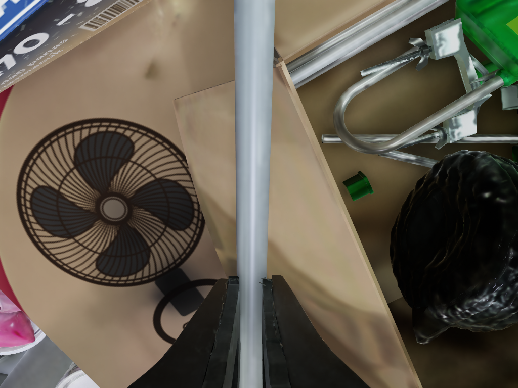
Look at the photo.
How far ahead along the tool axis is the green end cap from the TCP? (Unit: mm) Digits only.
166
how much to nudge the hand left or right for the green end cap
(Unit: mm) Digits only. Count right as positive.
+67
